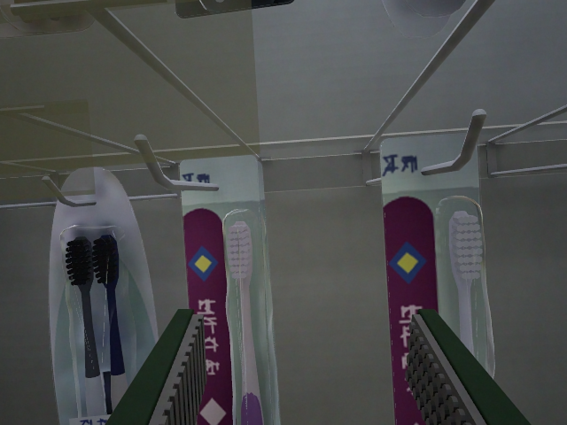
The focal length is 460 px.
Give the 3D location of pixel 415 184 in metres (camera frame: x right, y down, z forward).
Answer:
(0.059, -0.012, 0.204)

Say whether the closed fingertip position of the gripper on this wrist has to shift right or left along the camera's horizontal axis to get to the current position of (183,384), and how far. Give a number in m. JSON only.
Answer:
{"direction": "left", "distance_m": 0.029}

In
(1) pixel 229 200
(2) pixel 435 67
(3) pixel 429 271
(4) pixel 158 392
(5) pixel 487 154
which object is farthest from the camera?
(5) pixel 487 154

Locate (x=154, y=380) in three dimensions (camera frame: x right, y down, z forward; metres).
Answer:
(-0.028, 0.036, 0.100)

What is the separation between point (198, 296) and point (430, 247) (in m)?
0.12

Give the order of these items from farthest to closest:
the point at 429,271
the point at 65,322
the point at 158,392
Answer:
the point at 65,322, the point at 429,271, the point at 158,392

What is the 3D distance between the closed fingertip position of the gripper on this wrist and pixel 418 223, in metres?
0.09

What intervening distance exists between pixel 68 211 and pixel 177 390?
0.702 ft

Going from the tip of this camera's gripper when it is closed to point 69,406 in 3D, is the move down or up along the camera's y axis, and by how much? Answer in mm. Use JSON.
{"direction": "down", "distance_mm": 83}

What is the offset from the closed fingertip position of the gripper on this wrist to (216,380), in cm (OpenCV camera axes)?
(-4.2, 5.2, 11.1)

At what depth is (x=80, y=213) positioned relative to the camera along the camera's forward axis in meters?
0.28

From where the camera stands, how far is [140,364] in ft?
0.95

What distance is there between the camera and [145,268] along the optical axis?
28.7cm

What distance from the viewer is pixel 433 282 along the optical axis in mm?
205

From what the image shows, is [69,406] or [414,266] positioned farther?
[69,406]

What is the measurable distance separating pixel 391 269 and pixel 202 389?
0.11 metres

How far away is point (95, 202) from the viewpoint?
0.921 feet

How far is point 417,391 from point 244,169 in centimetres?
14.6

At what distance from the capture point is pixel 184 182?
0.18 metres

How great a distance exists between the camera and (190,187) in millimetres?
186

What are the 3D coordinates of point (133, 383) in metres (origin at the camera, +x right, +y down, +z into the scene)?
(-0.032, 0.037, 0.099)

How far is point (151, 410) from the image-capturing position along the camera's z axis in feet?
0.30

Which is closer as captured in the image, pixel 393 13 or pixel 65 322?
pixel 393 13

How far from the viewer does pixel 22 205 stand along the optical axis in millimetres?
390

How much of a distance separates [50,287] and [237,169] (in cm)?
14.3

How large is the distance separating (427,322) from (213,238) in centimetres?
14.2

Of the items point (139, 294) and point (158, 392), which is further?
point (139, 294)
